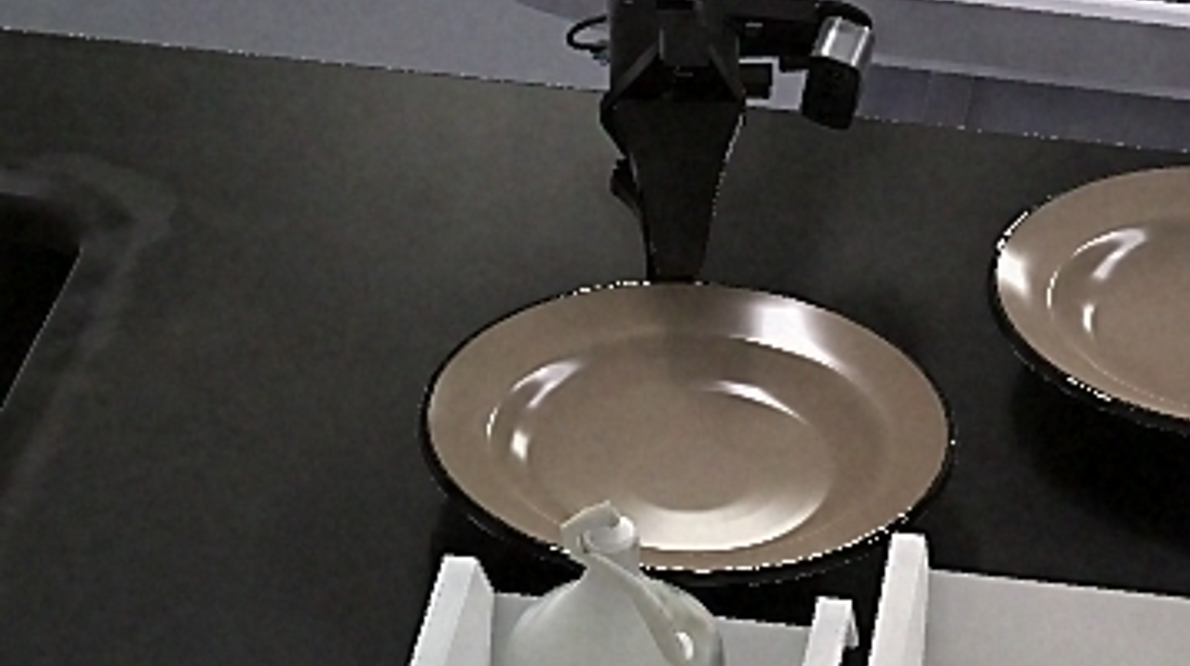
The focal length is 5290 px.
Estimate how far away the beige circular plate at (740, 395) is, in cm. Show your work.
Actual size: about 23.0 cm
Opposite edges: (431, 378), (944, 491)
Size in the image = sqrt((944 - 431)^2 + (491 - 378)^2) = 525 px
Depth = focal length * actual size / size in the image = 5290 * 23.0 / 525 = 231.8 cm
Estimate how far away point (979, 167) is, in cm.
256.4
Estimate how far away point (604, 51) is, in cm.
248.6
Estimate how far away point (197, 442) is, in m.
2.310
